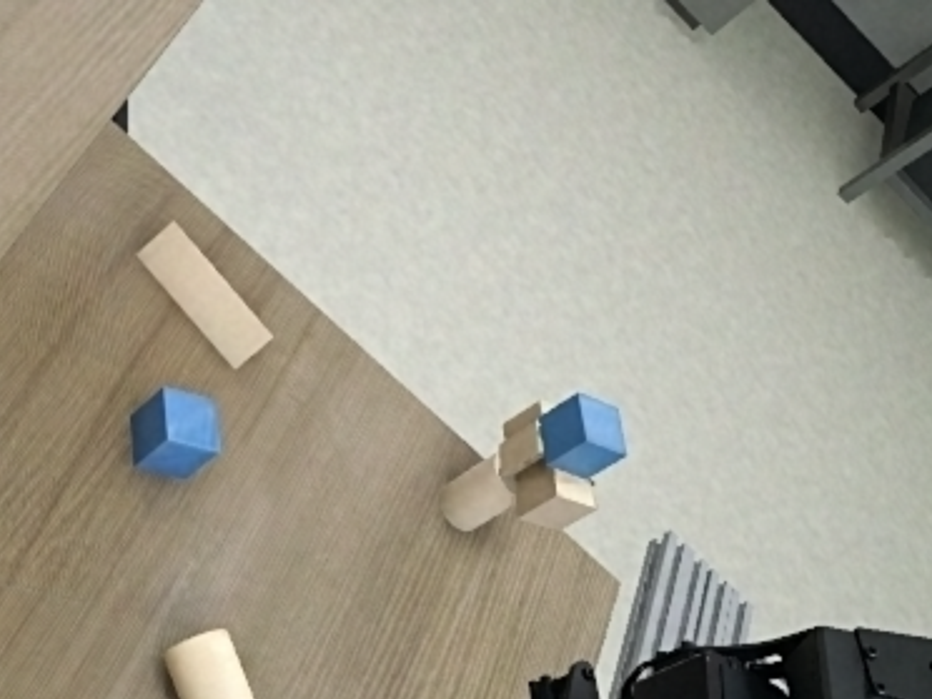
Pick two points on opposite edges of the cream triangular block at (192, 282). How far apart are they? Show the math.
Physical size: about 7.9 cm
Opposite edges: (154, 238), (253, 353)
Size in pixels = sqrt((253 - 154)^2 + (353 - 238)^2) = 152 px
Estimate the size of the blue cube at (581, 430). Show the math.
Physical size: about 4.7 cm
Opposite edges: (574, 393), (590, 478)
Size in pixels = sqrt((590 - 574)^2 + (478 - 393)^2) = 86 px
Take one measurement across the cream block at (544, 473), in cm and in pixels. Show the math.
Physical size: about 6.7 cm
Opposite edges: (514, 415), (571, 524)
Size in pixels = sqrt((571 - 514)^2 + (524 - 415)^2) = 123 px
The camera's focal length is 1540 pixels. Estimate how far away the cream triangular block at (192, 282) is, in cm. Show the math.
Distance = focal length * physical size / size in pixels = 1540 * 7.9 / 152 = 80.0 cm
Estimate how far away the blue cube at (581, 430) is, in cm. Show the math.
Distance = focal length * physical size / size in pixels = 1540 * 4.7 / 86 = 84.2 cm
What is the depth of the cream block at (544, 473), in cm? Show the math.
Distance = focal length * physical size / size in pixels = 1540 * 6.7 / 123 = 83.9 cm
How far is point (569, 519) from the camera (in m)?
0.826
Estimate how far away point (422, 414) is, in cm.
89.0
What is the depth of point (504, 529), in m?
0.887
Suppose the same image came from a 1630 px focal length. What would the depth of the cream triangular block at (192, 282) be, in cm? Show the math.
Distance = focal length * physical size / size in pixels = 1630 * 7.9 / 152 = 84.7 cm
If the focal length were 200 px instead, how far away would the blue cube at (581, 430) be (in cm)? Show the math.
Distance = focal length * physical size / size in pixels = 200 * 4.7 / 86 = 10.9 cm
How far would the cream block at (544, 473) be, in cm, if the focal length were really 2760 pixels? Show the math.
Distance = focal length * physical size / size in pixels = 2760 * 6.7 / 123 = 150.3 cm
